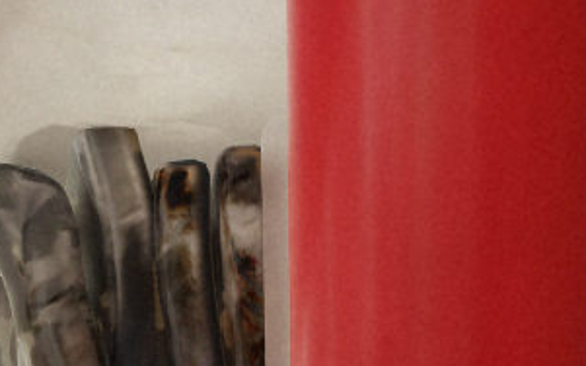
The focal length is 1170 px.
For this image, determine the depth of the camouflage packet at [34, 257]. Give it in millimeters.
Approximately 681mm.
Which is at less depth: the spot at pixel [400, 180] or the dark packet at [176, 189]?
The spot at pixel [400, 180].
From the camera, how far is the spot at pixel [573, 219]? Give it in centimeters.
Approximately 9.5cm.
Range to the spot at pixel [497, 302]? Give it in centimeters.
Approximately 9.4cm.
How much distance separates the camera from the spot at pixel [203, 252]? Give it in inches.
Approximately 27.2in.
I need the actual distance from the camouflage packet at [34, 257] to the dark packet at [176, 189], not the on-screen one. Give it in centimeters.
Approximately 9.1cm.
